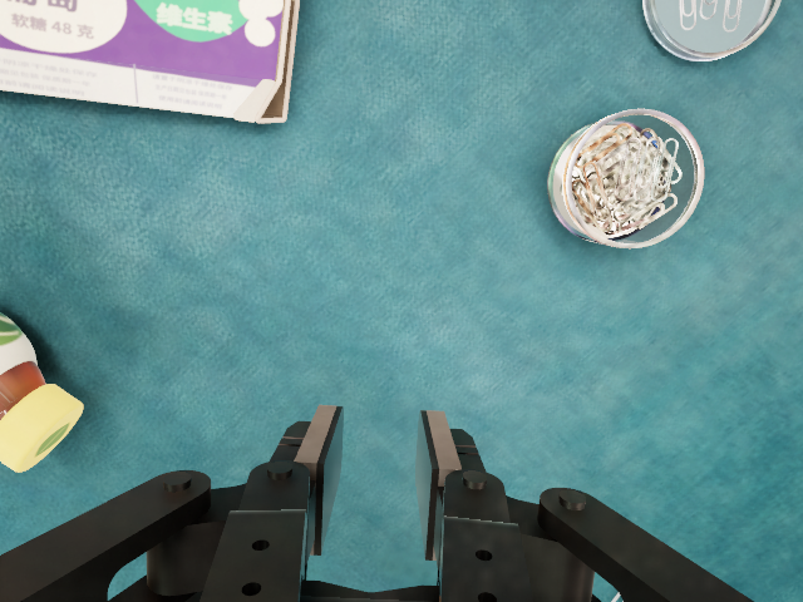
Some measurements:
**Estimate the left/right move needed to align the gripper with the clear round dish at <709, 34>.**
152mm right

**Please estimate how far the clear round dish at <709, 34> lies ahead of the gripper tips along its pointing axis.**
131mm

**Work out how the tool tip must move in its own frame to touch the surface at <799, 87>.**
199mm right, 122mm up and 132mm forward

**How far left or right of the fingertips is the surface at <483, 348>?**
51mm right

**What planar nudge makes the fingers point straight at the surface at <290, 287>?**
50mm left and 24mm up

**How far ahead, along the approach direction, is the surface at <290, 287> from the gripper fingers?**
138mm

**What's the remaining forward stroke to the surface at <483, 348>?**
136mm

